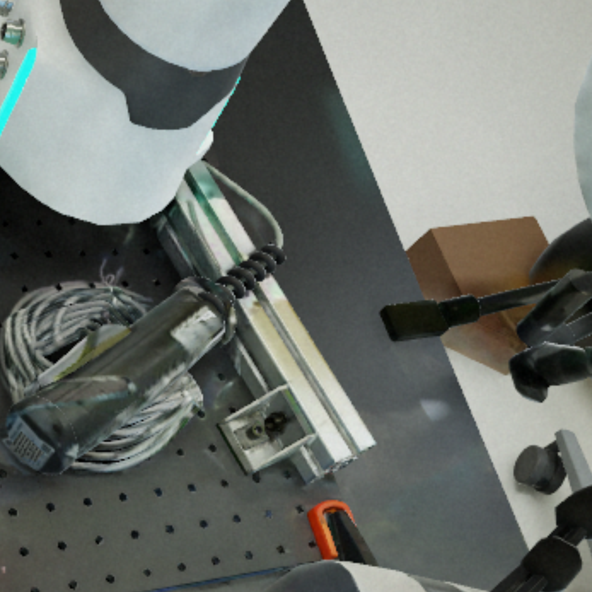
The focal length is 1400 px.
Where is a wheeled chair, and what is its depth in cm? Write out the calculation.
Pixel: (545, 468)
Opposite edges: (518, 483), (583, 455)
Span in pixels = √((583 − 518)² + (483 − 455)²) = 71 px
Actual span ≈ 10.1 cm
Distance = focal length × actual span ÷ span in pixels = 1400 × 10.1 ÷ 71 = 199.2 cm
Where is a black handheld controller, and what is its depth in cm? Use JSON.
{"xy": [62, 418], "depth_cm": 81.9}
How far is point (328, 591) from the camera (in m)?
0.455
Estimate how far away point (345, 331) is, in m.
1.037
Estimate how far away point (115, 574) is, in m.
0.847
